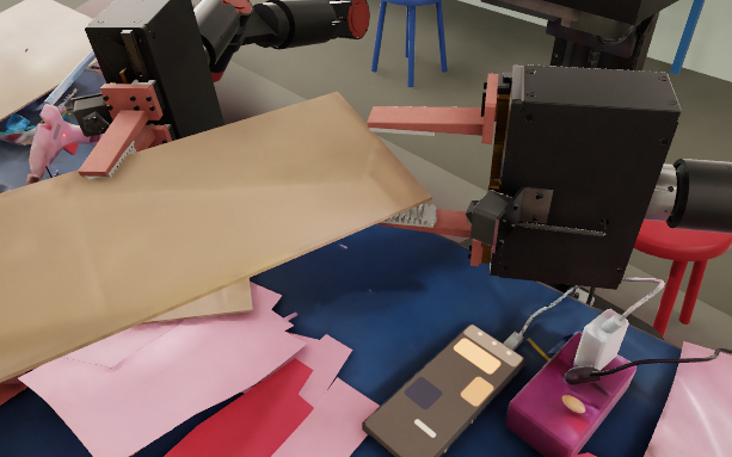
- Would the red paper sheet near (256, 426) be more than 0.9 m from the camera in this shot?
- no
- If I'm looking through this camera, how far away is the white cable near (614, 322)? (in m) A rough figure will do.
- 0.46 m
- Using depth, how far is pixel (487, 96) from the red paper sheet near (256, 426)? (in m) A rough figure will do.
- 0.36 m
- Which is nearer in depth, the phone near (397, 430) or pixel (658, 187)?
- pixel (658, 187)
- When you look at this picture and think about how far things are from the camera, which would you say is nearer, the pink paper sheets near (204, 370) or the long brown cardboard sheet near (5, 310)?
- the long brown cardboard sheet
